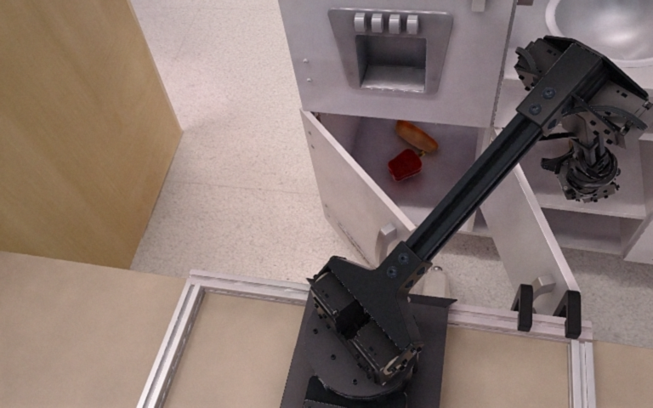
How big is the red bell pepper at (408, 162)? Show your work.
Real size ≈ 6.3 cm
Opposite edges: (388, 171), (420, 157)
Apparent size = √((420 − 388)² + (171 − 157)²) = 35 px
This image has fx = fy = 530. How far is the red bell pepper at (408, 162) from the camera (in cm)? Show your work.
Depth = focal length × real size ÷ apparent size = 530 × 6.3 ÷ 35 = 95.4 cm
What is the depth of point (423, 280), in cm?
99.7
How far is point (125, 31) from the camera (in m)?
1.036
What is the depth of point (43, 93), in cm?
82.5
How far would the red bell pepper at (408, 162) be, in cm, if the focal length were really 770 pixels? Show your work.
Depth = focal length × real size ÷ apparent size = 770 × 6.3 ÷ 35 = 138.6 cm
